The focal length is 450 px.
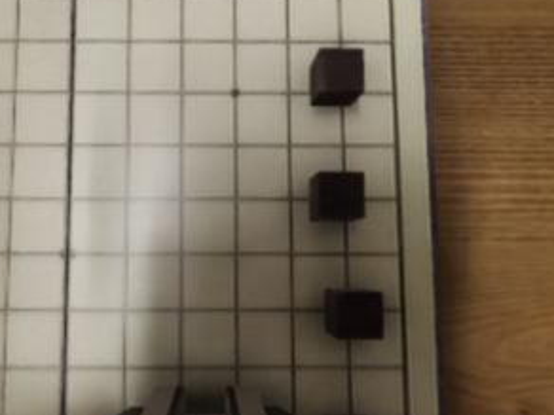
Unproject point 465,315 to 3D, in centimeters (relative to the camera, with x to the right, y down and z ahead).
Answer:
(5.2, 3.1, 13.7)

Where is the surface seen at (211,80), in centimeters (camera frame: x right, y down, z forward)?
(-1.8, -3.3, 11.6)

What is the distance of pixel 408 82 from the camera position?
12.5 centimetres

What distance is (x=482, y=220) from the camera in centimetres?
14.1

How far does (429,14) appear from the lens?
0.478 ft

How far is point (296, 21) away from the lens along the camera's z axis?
0.12 m

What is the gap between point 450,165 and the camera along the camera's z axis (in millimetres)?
141

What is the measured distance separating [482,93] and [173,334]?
0.376 ft

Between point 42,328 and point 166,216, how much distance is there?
0.04 metres

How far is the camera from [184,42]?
0.12 meters

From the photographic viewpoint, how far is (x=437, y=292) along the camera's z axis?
12.0 centimetres

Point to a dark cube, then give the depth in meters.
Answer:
(361, 317), 0.105 meters

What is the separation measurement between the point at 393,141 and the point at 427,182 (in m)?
0.01

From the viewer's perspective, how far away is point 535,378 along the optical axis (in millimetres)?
138

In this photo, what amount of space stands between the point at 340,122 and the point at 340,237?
30mm
